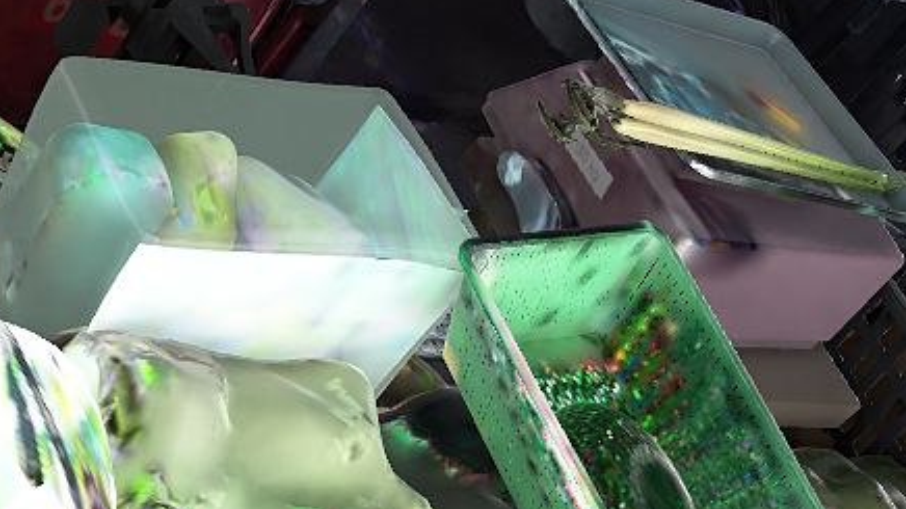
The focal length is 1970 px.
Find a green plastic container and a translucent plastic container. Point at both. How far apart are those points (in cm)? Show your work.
Green plastic container: pixel (512, 354), depth ~ 116.2 cm
Translucent plastic container: pixel (117, 175), depth ~ 109.4 cm
Difference in the image plane ~ 25.3 cm
Depth difference = 116.2 - 109.4 = 6.8 cm
Straight-line distance = sqrt(difference in the image plane**2 + depth difference**2) = sqrt(25.3**2 + 6.8**2) = 26.2 cm
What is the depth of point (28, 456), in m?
1.01
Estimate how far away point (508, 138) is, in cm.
159.5
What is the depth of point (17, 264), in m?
1.20
